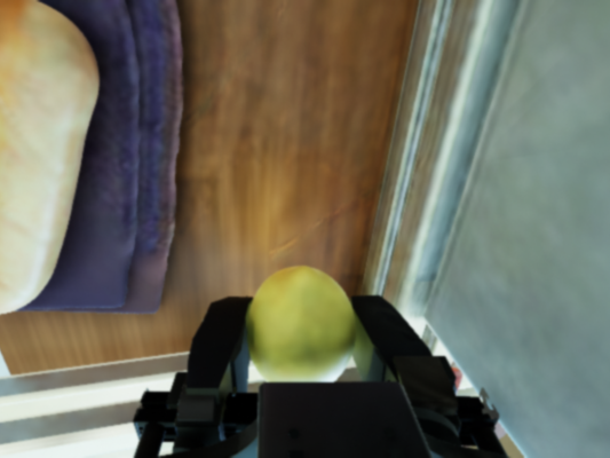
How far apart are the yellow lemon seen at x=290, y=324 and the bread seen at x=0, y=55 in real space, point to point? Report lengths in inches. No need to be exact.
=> 4 in.
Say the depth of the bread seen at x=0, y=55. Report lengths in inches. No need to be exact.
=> 3 in.
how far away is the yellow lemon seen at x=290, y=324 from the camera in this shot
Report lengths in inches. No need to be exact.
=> 5 in.
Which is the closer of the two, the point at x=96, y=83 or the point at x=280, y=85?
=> The point at x=96, y=83.
